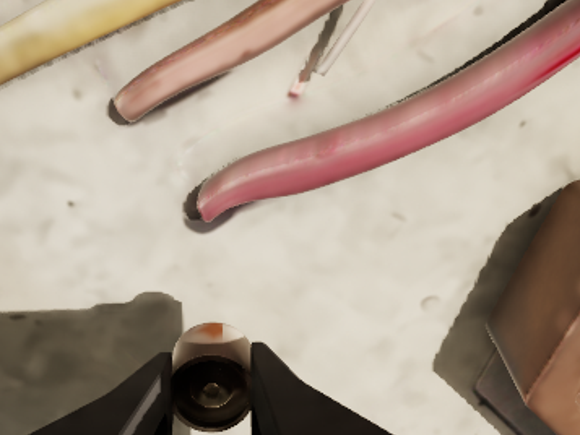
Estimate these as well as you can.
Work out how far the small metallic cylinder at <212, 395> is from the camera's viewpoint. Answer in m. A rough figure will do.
0.15 m

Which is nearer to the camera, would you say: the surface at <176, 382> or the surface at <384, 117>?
The surface at <176, 382>

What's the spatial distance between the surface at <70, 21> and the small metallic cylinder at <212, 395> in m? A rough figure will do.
0.10 m

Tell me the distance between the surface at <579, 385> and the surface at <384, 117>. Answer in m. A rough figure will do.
0.09 m

